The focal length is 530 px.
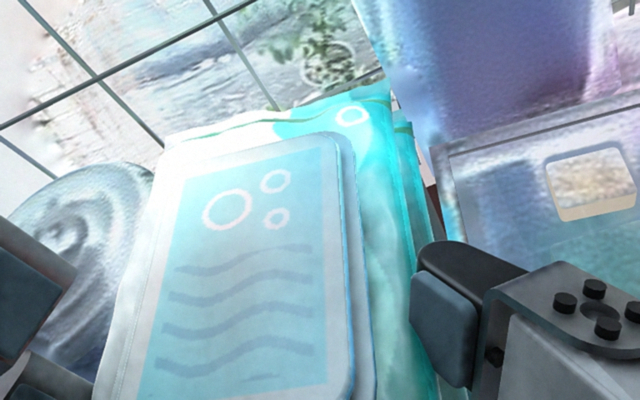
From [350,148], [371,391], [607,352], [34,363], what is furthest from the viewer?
[350,148]

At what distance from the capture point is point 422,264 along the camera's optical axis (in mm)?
119

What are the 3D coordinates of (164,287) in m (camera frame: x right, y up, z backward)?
(-0.042, -0.024, -0.144)

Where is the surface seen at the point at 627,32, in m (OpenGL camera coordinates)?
(0.138, 0.075, -0.237)

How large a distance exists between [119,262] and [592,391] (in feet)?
0.55

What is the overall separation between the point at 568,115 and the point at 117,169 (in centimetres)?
18.4

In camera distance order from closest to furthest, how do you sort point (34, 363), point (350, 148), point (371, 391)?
point (371, 391) < point (34, 363) < point (350, 148)

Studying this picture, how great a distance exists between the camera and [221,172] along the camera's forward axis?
0.17 meters

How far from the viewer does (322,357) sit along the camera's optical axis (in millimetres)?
116

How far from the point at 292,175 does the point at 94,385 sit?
78 mm

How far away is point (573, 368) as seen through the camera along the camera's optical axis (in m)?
0.09

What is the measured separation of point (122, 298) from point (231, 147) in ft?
0.20

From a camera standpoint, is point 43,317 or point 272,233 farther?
point 272,233

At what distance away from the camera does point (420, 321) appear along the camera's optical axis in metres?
0.12

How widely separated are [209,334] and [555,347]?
0.08 m

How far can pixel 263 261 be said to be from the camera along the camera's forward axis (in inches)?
5.49

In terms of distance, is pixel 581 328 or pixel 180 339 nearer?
pixel 581 328

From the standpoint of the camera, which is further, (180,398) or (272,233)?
(272,233)

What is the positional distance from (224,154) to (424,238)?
0.08 m

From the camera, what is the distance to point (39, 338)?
19.3 cm

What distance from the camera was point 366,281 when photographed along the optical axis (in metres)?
0.13

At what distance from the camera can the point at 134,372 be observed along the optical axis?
128mm

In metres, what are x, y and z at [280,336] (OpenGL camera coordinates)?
(-0.009, -0.032, -0.123)
